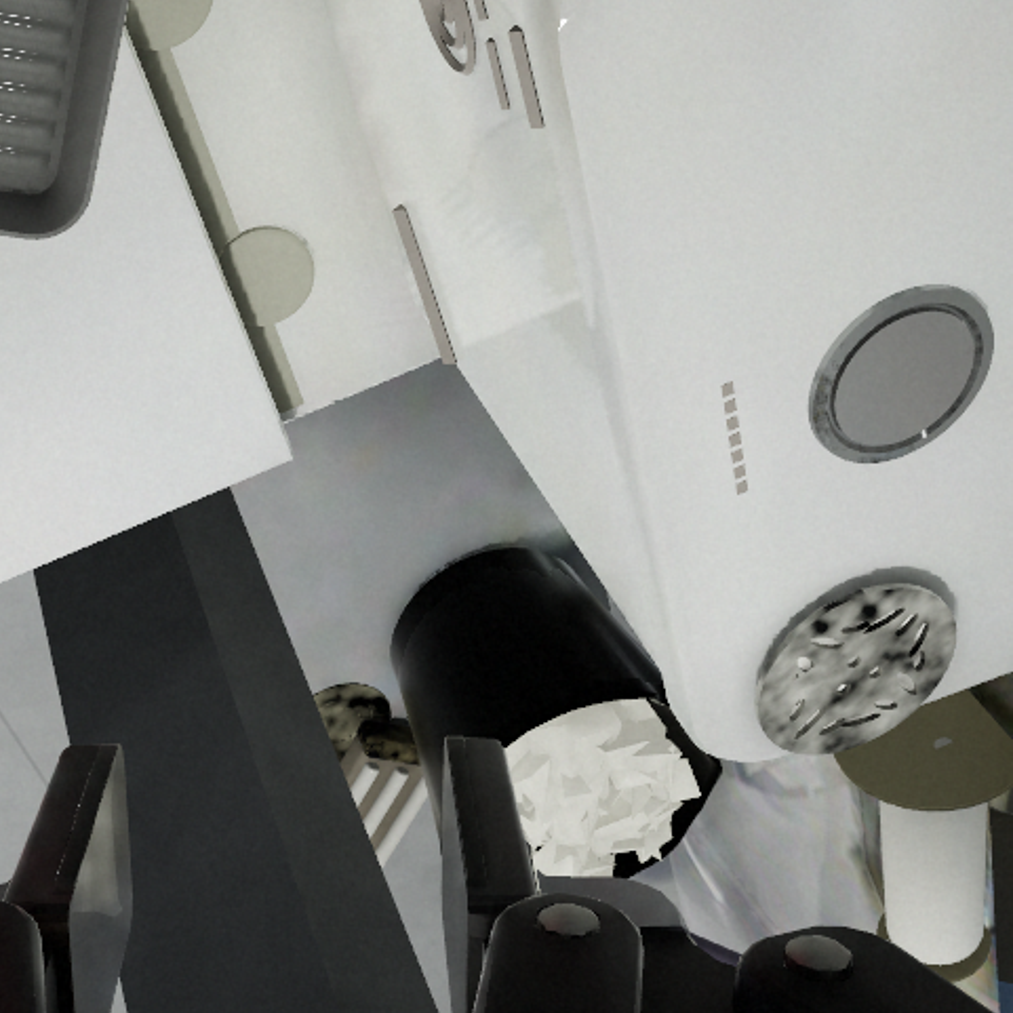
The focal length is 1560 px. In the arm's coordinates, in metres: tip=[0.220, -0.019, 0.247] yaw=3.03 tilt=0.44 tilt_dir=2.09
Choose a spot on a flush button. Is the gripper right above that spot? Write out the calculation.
Flush button: at (908, 346)
Spot straight below the gripper: (43, 125)
Error right in the picture ≈ 0.272 m
Error up in the picture ≈ -0.129 m
Picture right, in the arm's axes = (cos(yaw), sin(yaw)) = (cos(3.03), sin(3.03)) = (-0.994, 0.111)
Picture up, in the arm's axes = (-sin(yaw), cos(yaw)) = (-0.111, -0.994)
Move = error right × picture right + error up × picture up = 0.272 × (-0.994, 0.111) + (-0.129) × (-0.111, -0.994) = (-0.256, 0.158) m
Goal = tip + move = (0.220, -0.019) + (-0.256, 0.158) = (-0.036, 0.139) m
Length of the move = √((-0.256)² + 0.158²) = 0.301 m
Lined up (within 0.02 m)? 0.301 ≥ 0.02, so no
